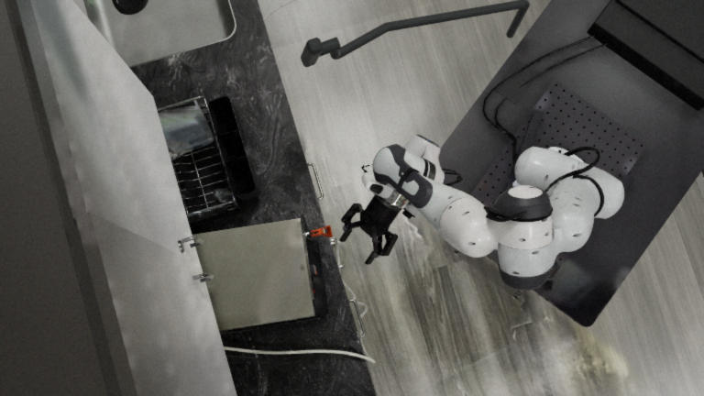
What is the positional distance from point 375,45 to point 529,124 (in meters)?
1.025

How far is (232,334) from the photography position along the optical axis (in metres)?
2.557

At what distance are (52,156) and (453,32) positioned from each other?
87.65 inches

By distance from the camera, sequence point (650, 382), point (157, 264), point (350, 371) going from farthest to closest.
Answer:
point (650, 382) → point (350, 371) → point (157, 264)

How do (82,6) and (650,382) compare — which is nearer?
(82,6)

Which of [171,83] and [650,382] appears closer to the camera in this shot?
[171,83]

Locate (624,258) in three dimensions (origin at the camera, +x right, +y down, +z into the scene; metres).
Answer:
(0.726, 0.162, 2.615)

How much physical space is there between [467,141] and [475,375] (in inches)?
40.62

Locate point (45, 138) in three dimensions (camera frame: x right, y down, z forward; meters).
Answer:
(-0.475, -0.092, 1.521)

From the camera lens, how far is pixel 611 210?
2221 mm

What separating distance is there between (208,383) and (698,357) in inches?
85.43

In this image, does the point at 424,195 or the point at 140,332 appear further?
the point at 424,195

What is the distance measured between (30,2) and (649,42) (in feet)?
5.945

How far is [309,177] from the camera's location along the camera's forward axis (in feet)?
8.569

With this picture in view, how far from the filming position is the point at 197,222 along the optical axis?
2.564 metres

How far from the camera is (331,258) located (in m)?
2.582

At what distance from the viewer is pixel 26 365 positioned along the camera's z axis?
47.35 inches

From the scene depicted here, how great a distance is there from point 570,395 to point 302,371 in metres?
1.204

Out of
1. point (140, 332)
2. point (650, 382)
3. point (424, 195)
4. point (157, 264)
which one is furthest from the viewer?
point (650, 382)

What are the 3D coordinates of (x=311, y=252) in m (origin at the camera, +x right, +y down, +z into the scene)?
(-0.107, 0.143, 2.572)

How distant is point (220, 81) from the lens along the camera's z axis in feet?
8.690

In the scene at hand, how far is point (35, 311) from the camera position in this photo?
121.2 centimetres

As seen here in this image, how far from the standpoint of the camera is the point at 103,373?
1.206 meters
